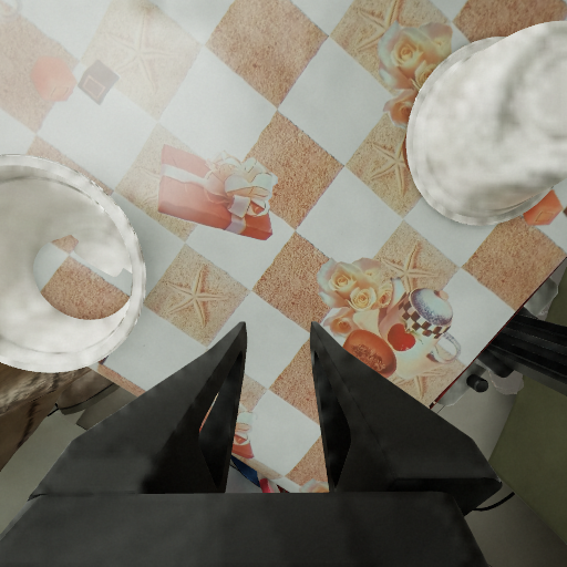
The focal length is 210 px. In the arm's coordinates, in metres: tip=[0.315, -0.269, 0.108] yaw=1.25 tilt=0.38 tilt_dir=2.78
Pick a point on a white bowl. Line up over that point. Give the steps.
White bowl: pixel (55, 202)
Where the gripper would land: (278, 300)
Offset right in the picture ~ -0.162 m
Offset up in the picture ~ 0.079 m
Picture right, in the arm's axes = (cos(yaw), sin(yaw)) = (cos(1.25), sin(1.25)) = (0.315, 0.949)
Picture up, in the arm's axes = (-sin(yaw), cos(yaw)) = (-0.949, 0.315)
Move = offset right * picture right + offset up * picture up = -0.162 * (0.315, 0.949) + 0.079 * (-0.949, 0.315) = (-0.126, -0.129) m
Target = tip + move = (0.315, -0.269) + (-0.126, -0.129) = (0.189, -0.398) m
Distance to move = sqrt((-0.126)**2 + (-0.129)**2) = 0.180 m
Already lined up (within 0.02 m)? 0.180 >= 0.02, so no
